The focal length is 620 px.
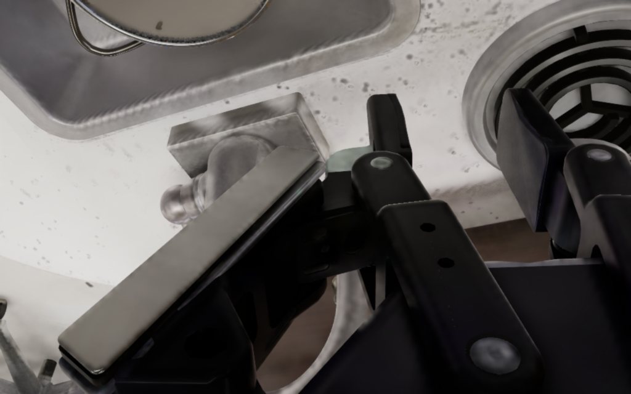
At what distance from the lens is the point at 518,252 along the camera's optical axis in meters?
0.425

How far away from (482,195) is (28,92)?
301mm

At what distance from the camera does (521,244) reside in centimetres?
42.8

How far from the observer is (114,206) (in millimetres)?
459

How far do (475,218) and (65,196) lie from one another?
0.983 ft

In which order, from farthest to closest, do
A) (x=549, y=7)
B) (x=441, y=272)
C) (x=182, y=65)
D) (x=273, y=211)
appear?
(x=182, y=65) → (x=549, y=7) → (x=273, y=211) → (x=441, y=272)

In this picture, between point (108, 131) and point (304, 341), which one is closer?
point (108, 131)

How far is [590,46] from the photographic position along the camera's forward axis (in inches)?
12.18

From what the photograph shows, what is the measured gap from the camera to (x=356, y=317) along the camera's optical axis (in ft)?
0.830

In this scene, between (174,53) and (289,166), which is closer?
(289,166)

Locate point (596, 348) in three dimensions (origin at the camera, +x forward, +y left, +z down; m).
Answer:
(0.082, -0.037, 0.020)

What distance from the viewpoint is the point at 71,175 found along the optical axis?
43.5 centimetres

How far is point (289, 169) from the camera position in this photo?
0.115m

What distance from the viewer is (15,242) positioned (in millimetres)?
502

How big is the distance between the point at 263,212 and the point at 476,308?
4.0cm

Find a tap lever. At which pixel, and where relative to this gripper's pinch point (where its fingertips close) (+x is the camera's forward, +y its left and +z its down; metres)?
[181,202], offset (0.207, 0.117, 0.024)

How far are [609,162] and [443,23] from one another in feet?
0.727

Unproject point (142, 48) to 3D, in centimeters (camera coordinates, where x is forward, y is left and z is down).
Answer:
(40.9, 11.5, -9.8)
